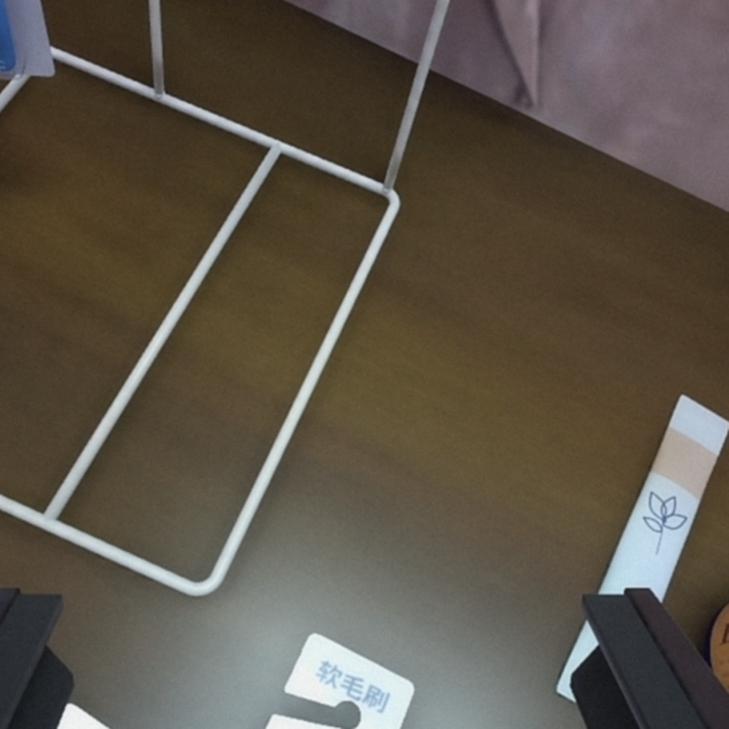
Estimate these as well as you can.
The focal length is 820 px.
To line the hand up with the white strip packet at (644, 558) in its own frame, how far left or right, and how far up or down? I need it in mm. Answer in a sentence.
Move 125 millimetres to the right and 80 millimetres down.
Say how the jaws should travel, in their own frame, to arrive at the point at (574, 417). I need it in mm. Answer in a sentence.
Measured from the fingertips in the gripper's own frame, the point at (574, 417) lies 108 millimetres to the right, 42 millimetres down and 180 millimetres forward.
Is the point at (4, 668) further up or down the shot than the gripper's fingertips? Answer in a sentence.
The point at (4, 668) is further down in the shot.
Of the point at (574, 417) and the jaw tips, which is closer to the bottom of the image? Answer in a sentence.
The jaw tips are closer to the bottom edge than the point at (574, 417).
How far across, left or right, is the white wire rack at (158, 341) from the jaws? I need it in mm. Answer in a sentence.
It's 65 millimetres to the left.
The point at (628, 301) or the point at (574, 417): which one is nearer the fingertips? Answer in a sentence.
My pick is the point at (574, 417).
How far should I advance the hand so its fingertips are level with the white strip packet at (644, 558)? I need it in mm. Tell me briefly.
132 millimetres in the pointing direction.
